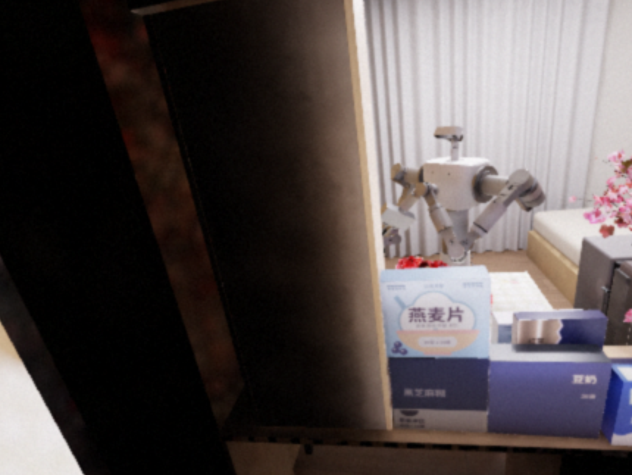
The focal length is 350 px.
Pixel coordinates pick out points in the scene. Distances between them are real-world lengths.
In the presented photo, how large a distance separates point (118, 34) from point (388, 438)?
51.16 inches

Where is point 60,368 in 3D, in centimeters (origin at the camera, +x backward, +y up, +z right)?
(-126.4, -46.3, -89.2)

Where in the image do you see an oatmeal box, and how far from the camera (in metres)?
(432,299), 0.859 metres

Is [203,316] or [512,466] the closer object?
[203,316]

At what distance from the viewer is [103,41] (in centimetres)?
85.3

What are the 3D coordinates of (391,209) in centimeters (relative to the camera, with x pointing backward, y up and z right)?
(-155.6, 12.4, 34.6)

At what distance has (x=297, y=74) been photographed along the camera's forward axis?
2.434ft

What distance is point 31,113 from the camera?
92.5 cm

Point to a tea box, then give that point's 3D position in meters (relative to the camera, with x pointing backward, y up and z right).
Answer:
[528, 322], at (-0.915, -0.235, 0.584)

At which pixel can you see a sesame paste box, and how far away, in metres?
(459, 386), 0.928 metres

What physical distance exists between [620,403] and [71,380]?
1.698m

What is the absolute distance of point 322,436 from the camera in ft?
3.443

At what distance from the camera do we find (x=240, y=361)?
1.045 meters

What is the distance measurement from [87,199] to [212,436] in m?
0.863

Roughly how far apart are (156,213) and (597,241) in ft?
5.870

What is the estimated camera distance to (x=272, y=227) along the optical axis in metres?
0.874

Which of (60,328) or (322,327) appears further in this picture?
(60,328)

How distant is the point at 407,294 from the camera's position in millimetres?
871

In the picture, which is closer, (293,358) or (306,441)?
(293,358)

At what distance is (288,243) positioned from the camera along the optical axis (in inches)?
34.67

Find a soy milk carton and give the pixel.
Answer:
[521,387]
